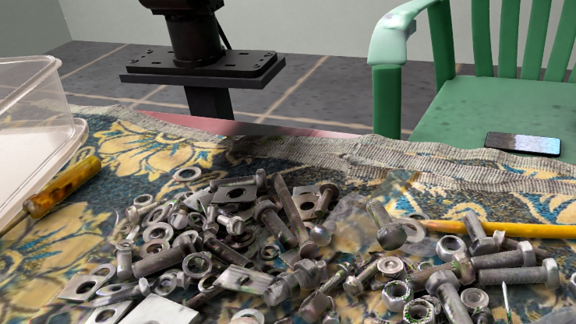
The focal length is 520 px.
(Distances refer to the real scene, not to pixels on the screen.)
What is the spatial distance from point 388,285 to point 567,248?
126 millimetres

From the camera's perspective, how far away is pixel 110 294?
0.351 m

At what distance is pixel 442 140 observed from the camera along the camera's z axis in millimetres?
1141

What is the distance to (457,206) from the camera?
1.270 ft

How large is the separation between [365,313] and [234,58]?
0.449 metres

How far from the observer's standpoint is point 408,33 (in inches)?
45.82

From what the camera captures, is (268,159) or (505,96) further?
(505,96)

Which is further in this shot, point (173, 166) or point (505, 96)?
point (505, 96)

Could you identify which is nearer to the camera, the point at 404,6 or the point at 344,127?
the point at 404,6

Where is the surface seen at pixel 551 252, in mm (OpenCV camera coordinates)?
(172, 59, 333)

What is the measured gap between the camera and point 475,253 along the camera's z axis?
32.9 centimetres

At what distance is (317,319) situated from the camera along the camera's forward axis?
1.024 feet

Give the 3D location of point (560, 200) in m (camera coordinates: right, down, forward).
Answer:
(0.200, 0.028, 0.374)

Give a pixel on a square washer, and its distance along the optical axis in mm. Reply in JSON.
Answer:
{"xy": [235, 272], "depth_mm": 333}

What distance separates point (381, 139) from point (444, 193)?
0.362ft

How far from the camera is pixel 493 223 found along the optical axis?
0.351 m

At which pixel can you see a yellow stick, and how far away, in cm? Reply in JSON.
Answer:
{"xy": [570, 232], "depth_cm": 33.6}

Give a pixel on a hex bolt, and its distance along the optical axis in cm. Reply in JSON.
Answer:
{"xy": [475, 227], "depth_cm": 33.9}

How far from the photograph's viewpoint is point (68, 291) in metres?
0.357

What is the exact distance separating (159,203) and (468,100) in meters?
1.046
